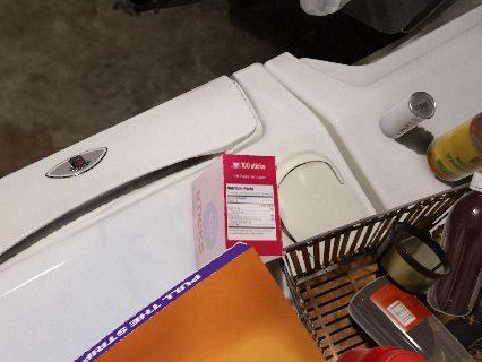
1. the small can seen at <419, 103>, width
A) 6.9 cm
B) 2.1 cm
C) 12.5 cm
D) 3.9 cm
D
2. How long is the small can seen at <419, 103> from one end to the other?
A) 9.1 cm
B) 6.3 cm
A
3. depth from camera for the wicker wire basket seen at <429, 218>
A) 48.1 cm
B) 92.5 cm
B
